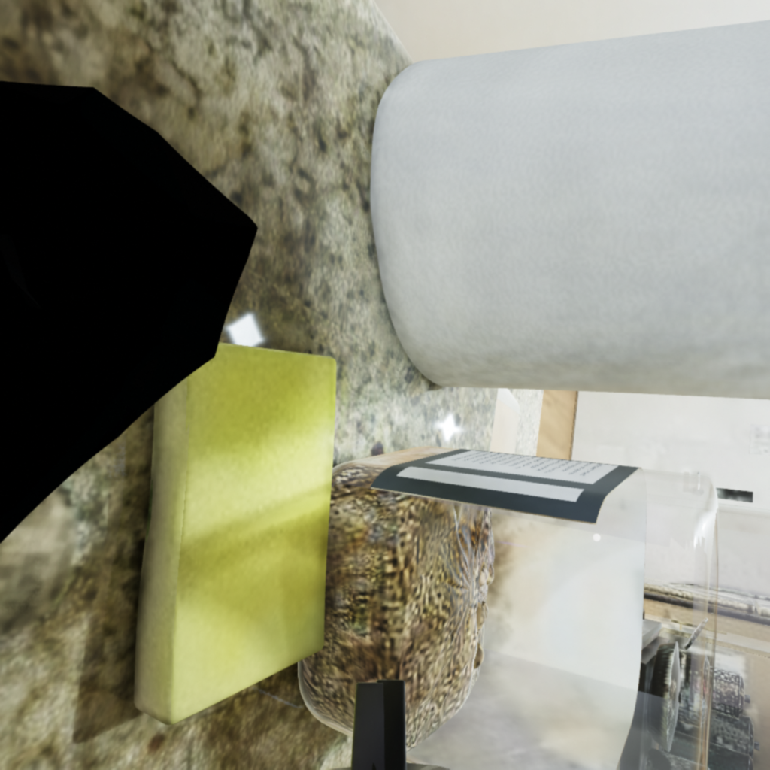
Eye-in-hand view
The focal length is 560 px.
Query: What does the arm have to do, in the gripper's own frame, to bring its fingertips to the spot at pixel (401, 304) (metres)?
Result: right 0.009, up 0.119, forward 0.145
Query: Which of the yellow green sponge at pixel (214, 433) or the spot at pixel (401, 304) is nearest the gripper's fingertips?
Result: yellow green sponge
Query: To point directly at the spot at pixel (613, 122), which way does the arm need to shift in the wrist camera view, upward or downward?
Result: up
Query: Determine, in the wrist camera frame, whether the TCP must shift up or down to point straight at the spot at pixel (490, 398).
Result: up
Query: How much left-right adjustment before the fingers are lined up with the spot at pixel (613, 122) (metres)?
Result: right 0.087
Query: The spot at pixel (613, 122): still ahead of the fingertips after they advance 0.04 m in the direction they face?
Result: Yes
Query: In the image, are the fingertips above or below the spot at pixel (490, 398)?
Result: Below
